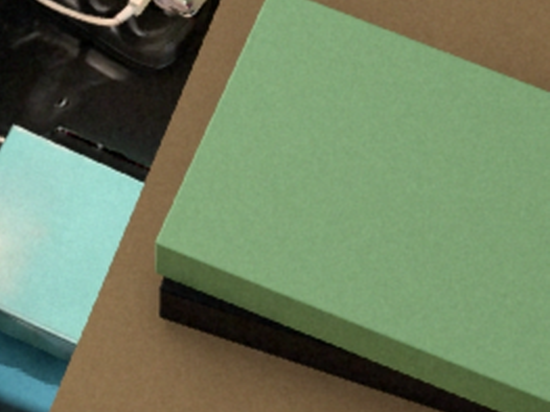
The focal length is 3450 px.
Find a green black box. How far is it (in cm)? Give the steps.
Location: (354, 224)
Edges: (347, 349), (464, 60)
Apparent size = √((464 − 347)² + (349 − 60)²) = 312 px
Real size ≈ 10.5 cm
Distance = focal length × real size / apparent size = 3450 × 10.5 / 312 = 116.1 cm
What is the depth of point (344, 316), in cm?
111.4
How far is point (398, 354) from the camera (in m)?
1.121
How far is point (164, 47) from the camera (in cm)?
188.1
